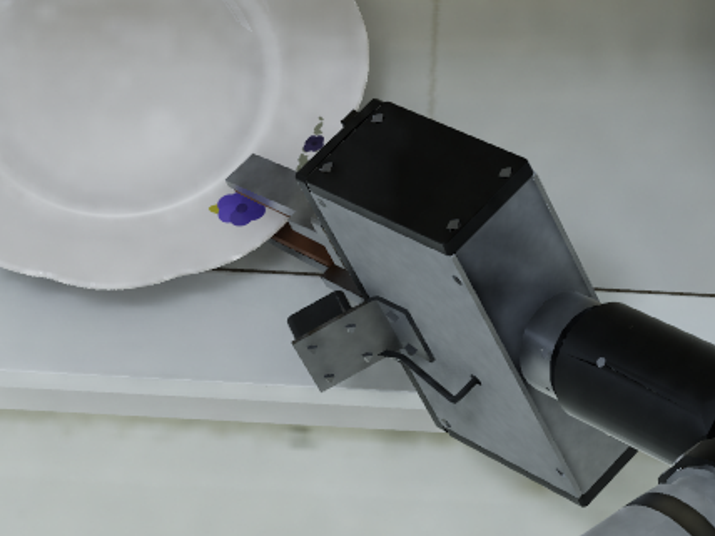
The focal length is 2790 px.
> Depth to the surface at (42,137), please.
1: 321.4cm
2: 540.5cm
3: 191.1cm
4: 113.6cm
4
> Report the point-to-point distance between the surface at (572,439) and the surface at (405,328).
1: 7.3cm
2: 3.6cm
1
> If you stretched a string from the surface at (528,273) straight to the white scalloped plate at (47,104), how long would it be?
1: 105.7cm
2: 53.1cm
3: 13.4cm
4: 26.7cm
4
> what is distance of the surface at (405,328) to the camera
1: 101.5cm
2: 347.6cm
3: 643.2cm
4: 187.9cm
1
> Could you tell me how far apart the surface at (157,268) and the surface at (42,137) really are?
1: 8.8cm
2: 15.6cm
1
